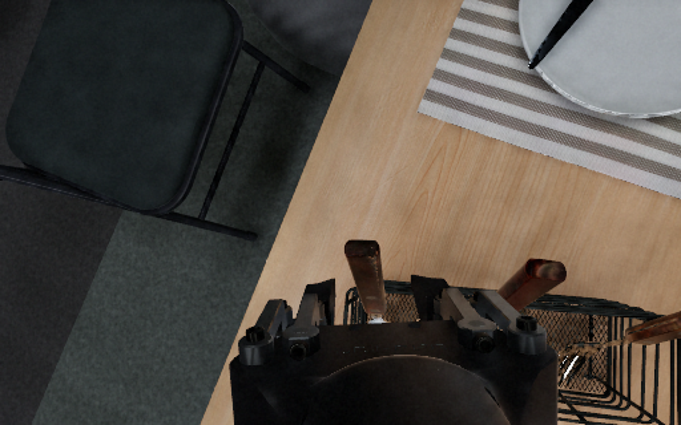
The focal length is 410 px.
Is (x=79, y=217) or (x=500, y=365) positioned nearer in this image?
(x=500, y=365)

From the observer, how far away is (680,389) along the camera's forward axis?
241 mm

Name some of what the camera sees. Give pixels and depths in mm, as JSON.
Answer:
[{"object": "folding chair", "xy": [135, 88], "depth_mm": 669}, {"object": "black wire cutlery basket", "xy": [608, 391], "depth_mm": 331}, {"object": "brown wooden handled knife", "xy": [568, 13], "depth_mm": 372}]

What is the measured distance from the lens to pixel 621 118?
1.231 ft

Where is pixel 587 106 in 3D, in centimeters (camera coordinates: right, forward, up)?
(22.0, 36.6, 9.4)

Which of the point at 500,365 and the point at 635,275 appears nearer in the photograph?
the point at 500,365

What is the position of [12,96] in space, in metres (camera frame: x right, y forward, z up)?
(-1.017, 1.271, 0.361)

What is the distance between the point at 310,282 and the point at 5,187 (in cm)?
129.4

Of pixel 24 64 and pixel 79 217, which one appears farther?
pixel 24 64

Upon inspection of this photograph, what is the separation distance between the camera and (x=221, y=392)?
42.2cm

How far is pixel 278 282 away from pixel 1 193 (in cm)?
127.3

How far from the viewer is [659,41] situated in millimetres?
372

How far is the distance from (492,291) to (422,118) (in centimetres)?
29.1

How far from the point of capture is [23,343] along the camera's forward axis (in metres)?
1.179

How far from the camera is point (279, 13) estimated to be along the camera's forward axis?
0.852 m

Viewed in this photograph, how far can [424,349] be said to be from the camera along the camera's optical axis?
0.119 m

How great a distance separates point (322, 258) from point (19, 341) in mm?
1233

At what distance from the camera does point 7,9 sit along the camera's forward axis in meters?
1.307
